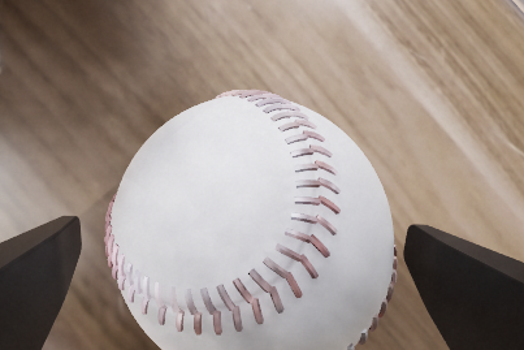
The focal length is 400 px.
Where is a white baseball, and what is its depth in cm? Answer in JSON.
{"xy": [259, 251], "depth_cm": 7.4}
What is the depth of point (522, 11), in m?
0.195
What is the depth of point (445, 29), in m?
0.184
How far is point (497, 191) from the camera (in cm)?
17.3
